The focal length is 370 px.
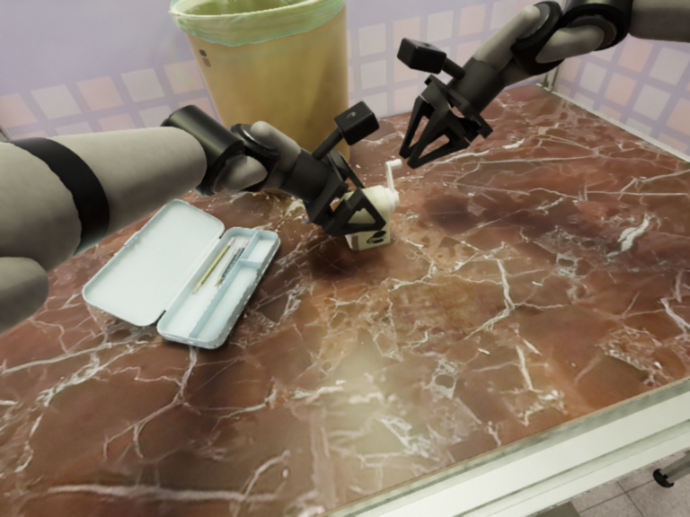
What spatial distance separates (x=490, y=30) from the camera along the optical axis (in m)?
0.83

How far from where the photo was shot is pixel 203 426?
1.236ft

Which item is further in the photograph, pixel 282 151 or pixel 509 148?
pixel 509 148

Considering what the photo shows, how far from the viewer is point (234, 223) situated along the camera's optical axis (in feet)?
2.02

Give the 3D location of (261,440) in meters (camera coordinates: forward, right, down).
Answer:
(0.362, -0.082, 0.179)

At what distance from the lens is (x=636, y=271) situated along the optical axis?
18.42 inches

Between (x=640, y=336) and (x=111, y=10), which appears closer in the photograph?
(x=640, y=336)

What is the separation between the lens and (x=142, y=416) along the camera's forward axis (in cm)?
39.1

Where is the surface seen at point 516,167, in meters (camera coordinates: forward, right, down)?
(0.656, 0.306, -0.163)

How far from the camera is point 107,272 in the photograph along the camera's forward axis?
0.47m

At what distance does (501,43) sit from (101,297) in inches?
21.93

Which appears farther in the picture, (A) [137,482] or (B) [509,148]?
(B) [509,148]

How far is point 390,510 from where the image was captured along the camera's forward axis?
336mm

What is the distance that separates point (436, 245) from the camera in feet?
1.75

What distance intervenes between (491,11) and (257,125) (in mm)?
720

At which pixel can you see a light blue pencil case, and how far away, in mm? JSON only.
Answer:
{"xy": [160, 249], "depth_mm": 517}

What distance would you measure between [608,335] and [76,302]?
68.1cm

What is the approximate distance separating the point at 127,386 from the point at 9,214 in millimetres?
332
